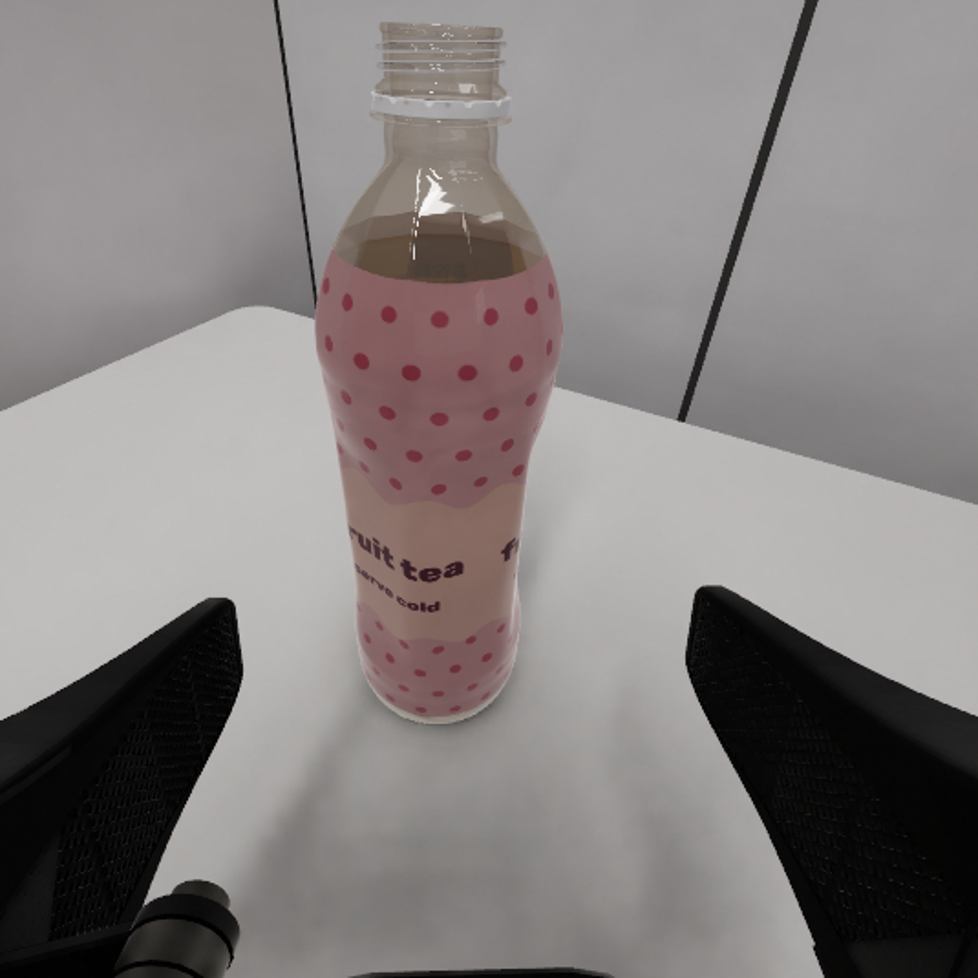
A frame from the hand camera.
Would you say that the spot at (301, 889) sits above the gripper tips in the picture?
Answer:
No.
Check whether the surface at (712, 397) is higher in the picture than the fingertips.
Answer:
Yes.
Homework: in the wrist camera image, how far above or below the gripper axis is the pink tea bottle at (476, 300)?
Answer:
6.9cm up.
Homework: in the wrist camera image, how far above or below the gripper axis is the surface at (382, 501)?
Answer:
1.4cm up.
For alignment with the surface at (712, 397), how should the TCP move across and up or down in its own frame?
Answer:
20.8cm right / 2.7cm down.
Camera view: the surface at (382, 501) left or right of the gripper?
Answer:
Left.
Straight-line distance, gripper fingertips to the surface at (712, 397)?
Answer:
40.5cm.
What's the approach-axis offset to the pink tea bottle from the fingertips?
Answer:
1.7cm.
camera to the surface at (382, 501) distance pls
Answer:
15.4cm.
